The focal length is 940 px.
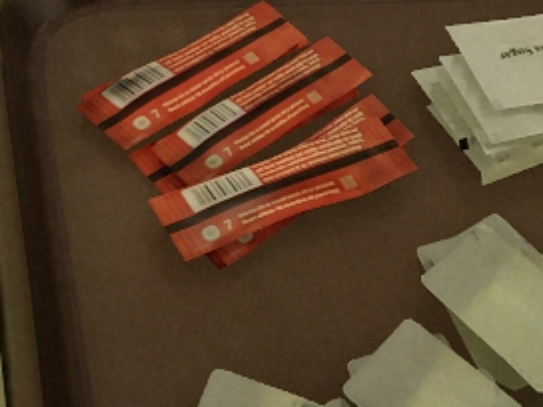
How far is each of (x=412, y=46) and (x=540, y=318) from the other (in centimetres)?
14.1

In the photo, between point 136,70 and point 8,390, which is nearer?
point 8,390

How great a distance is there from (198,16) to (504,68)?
0.125m

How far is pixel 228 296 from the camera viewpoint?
31.1cm

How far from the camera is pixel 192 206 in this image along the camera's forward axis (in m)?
0.310

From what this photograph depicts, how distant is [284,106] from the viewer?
13.76 inches

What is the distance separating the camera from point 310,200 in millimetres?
319

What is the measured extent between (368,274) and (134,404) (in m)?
0.093

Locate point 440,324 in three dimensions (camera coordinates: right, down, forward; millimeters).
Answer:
(58, 41, 319)

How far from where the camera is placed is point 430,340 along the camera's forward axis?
0.295 metres

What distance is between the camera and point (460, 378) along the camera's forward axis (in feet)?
0.948

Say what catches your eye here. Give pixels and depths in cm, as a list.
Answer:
- coffee stick (192,148): 33.2 cm
- sugar sachet (532,74): 34.8 cm

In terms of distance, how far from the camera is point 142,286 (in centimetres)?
30.8

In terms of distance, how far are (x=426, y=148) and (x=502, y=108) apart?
3.8 centimetres

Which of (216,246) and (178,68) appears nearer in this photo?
(216,246)

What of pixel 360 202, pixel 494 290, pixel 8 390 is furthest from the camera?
pixel 360 202

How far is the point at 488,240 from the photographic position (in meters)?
0.322

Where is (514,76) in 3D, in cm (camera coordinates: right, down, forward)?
(9.0, -4.7, 34.7)
